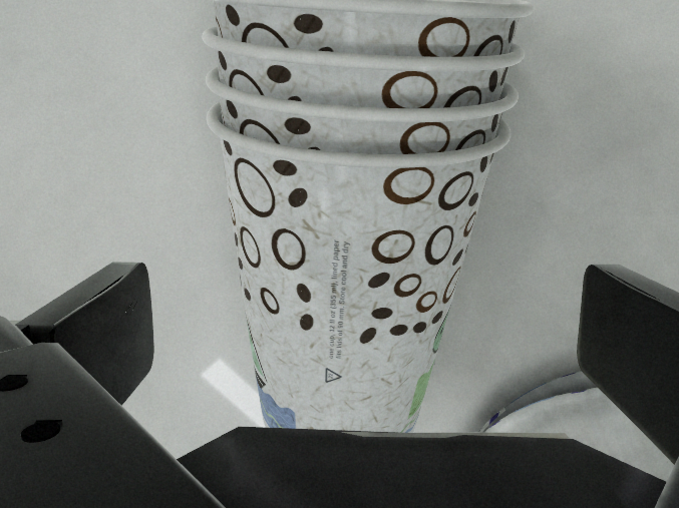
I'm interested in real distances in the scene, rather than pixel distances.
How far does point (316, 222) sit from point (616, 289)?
0.232 ft

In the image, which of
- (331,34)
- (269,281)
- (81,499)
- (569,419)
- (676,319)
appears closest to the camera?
(81,499)

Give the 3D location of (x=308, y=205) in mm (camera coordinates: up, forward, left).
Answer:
(12, 139, 8)

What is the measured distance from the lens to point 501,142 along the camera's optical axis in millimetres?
146

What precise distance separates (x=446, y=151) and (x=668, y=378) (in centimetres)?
7.0

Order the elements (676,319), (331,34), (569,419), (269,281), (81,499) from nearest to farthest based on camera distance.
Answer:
(81,499), (676,319), (331,34), (269,281), (569,419)

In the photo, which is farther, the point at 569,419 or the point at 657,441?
the point at 569,419

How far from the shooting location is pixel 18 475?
3.2 centimetres

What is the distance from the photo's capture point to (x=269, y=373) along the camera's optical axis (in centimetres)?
18.1

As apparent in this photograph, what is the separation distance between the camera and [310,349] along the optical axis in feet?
0.538

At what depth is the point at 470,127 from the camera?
138 millimetres

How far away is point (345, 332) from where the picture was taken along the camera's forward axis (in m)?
0.158

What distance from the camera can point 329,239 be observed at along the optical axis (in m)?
0.143

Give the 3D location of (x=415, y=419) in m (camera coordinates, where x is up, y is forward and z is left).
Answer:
(-0.059, 0.200, -0.027)

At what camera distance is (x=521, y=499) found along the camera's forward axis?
0.041 meters

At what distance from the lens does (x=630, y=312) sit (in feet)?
0.304

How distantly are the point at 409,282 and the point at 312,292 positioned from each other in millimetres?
27

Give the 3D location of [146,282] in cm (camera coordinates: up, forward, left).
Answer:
(-0.5, 10.9, 3.8)

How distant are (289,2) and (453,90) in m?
0.042

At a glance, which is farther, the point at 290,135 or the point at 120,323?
the point at 290,135

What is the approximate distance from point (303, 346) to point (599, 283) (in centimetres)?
8.7

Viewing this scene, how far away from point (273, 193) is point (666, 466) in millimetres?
189

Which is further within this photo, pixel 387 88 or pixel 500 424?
pixel 500 424
